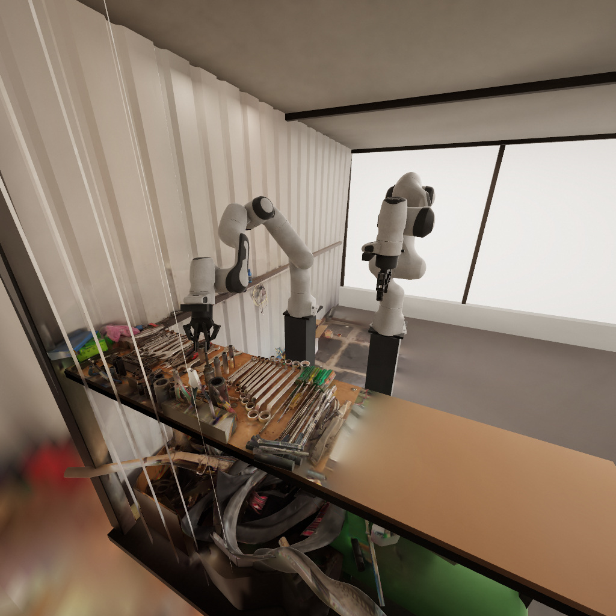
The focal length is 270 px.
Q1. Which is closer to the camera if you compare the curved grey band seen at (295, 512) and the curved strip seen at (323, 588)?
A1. Between the curved strip seen at (323, 588) and the curved grey band seen at (295, 512), the nearer to the camera turns out to be the curved strip.

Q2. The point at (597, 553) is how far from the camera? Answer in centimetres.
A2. The estimated depth of the point at (597, 553) from the camera is 51.5 cm.

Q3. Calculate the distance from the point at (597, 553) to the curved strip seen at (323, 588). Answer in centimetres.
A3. Measured in 3D, the distance from the point at (597, 553) to the curved strip seen at (323, 588) is 74.5 cm.

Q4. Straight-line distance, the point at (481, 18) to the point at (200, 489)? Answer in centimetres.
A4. Going straight from the point at (481, 18) to the point at (200, 489) covers 246.9 cm.

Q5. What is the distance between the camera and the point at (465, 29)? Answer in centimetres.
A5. The distance from the camera to the point at (465, 29) is 105.3 cm.

